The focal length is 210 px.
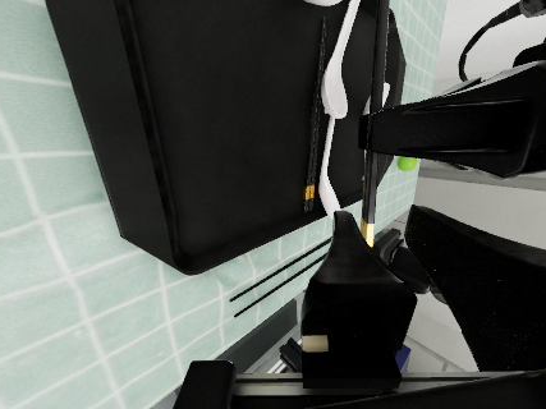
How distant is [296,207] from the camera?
277 mm

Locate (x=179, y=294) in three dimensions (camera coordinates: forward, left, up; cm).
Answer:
(20.4, 8.4, -8.4)

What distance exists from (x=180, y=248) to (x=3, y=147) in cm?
11.4

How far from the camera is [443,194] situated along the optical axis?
5.061 ft

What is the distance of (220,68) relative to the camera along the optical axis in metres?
0.180

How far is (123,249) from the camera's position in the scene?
169 millimetres

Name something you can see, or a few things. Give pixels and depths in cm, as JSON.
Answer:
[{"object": "white spoon", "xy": [334, 99], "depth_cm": 25.9}]

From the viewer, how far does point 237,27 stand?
0.181 metres

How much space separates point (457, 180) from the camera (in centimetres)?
146.4

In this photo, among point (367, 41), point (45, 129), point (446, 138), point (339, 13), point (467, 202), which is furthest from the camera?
point (467, 202)

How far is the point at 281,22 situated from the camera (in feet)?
0.673

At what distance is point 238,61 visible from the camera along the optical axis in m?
0.188

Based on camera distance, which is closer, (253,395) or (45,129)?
(253,395)

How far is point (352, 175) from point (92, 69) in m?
0.330

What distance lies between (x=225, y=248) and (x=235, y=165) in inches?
3.29

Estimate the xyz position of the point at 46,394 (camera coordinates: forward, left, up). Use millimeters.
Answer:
(160, 153, -131)

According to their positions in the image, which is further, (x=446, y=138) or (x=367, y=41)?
(x=367, y=41)

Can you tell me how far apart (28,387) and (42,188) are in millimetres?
133
